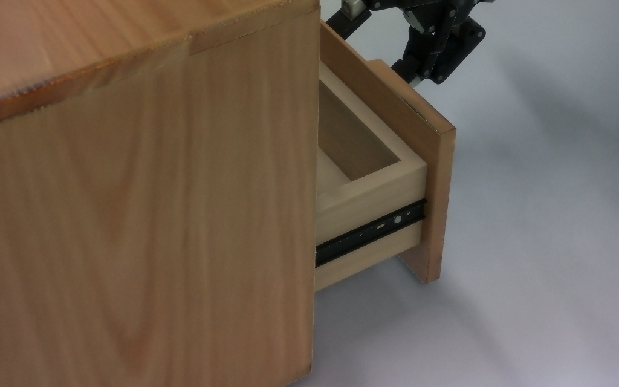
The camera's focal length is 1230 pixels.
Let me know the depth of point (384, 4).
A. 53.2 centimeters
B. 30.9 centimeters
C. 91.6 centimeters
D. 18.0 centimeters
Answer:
C. 91.6 centimeters
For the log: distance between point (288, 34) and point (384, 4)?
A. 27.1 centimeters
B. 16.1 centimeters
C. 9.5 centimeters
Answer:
A. 27.1 centimeters
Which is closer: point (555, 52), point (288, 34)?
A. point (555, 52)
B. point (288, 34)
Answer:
B. point (288, 34)
